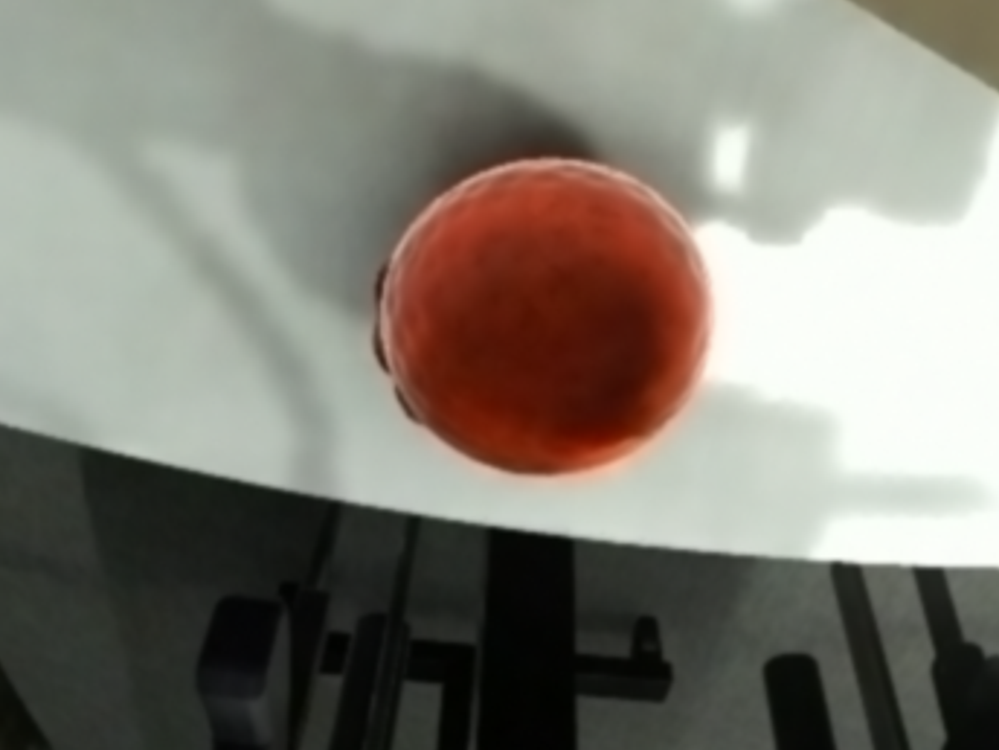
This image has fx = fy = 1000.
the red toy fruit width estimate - 0.04 m.
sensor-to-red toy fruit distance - 0.11 m.
